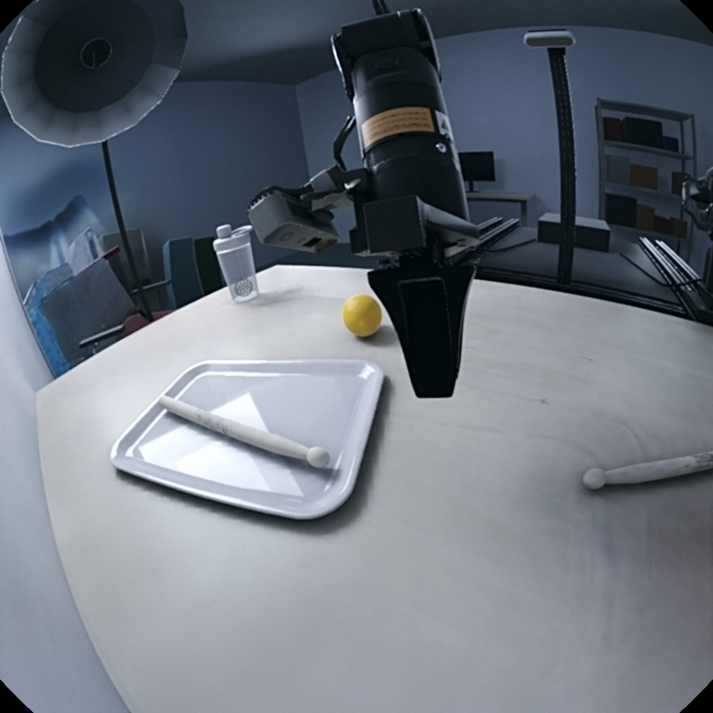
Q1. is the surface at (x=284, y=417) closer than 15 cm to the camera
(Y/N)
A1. N

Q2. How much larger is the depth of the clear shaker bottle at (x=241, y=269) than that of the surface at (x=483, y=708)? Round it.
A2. Approximately 52 cm.

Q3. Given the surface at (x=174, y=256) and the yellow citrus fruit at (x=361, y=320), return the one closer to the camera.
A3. The yellow citrus fruit at (x=361, y=320) is nearer.

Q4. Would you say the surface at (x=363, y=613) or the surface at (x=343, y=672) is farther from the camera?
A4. The surface at (x=363, y=613) is more distant.

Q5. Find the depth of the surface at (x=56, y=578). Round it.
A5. It's 13 cm away.

